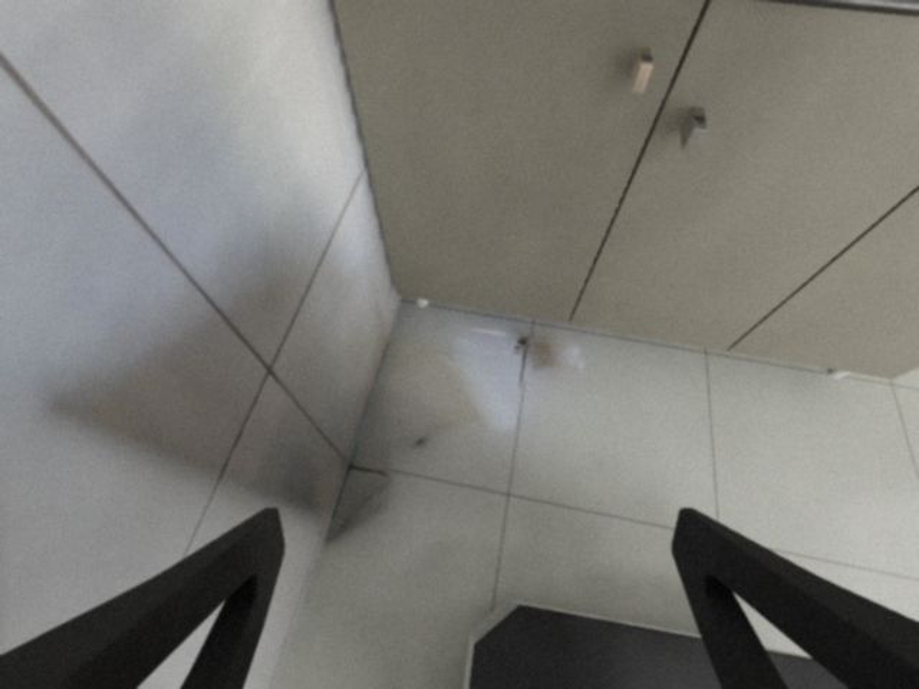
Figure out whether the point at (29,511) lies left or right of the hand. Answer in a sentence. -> To bring the tool in line with the point at (29,511), nudge it left.
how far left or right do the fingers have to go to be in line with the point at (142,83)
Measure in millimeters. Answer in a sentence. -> The lateral offset of the point at (142,83) from the gripper fingertips is 244 mm left.
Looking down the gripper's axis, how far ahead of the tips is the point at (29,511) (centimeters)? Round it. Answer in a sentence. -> Looking down the gripper's axis, the fingertips are behind the point at (29,511) by 15 cm.
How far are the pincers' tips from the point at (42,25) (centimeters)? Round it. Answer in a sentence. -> The straight-line distance between the gripper tips and the point at (42,25) is 38 cm.
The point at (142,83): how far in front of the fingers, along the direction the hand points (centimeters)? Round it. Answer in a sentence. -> The along-axis distance from the fingertips to the point at (142,83) works out to 30 cm.
